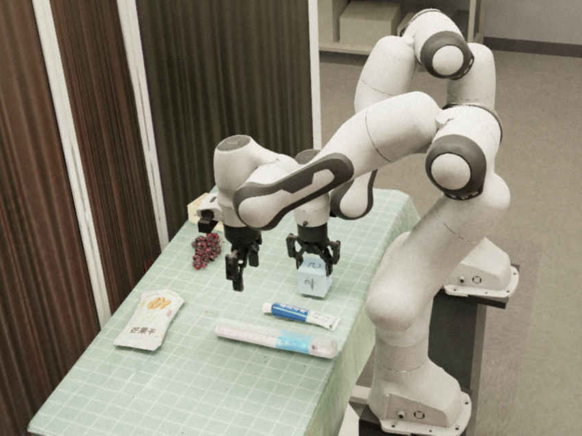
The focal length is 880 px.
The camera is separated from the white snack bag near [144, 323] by 2.2 metres.
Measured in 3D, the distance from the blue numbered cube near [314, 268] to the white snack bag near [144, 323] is 0.4 metres.
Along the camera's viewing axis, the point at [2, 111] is 2.0 metres out.
